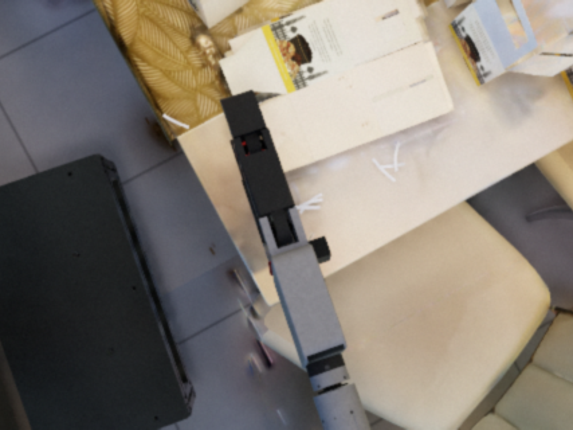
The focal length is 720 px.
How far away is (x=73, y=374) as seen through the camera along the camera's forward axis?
4.282 ft

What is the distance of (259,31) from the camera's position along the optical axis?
997mm

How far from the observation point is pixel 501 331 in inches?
51.82

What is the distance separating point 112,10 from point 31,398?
28.09 inches

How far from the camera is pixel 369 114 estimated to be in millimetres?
1006

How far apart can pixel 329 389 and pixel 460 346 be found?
607 millimetres

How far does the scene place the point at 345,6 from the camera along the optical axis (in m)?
1.01

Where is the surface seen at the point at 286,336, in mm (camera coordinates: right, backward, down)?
(0, -1291, 218)

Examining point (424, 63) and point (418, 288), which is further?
point (418, 288)

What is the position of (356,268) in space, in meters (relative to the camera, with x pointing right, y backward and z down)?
(0.127, -1.302, 0.096)

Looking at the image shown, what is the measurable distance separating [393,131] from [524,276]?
1.583 ft

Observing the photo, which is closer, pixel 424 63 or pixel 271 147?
pixel 271 147

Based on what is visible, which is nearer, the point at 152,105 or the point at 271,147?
the point at 271,147

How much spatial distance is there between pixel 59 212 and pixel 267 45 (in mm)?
549

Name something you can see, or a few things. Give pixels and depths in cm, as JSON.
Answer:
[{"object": "white box", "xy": [506, 46], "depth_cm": 91.6}, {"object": "cream cardboard packaging", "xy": [431, 51], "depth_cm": 101.7}]

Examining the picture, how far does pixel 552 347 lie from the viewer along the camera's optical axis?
1.26 metres

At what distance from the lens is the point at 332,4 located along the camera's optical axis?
3.301ft

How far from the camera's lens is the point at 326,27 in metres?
1.00
